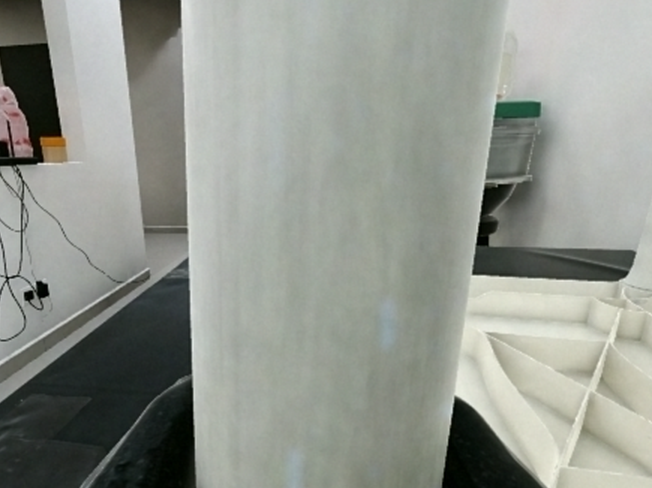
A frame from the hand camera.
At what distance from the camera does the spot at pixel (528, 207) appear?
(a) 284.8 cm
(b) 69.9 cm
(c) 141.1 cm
(c)
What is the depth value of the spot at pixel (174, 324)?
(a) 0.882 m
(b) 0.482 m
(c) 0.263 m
(b)
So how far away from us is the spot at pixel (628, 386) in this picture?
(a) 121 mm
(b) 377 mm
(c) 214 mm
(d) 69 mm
(b)
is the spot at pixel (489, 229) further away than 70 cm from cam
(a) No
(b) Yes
(b)
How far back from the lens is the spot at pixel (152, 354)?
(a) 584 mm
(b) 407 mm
(b)
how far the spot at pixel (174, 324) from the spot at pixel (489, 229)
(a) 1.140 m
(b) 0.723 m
(a)
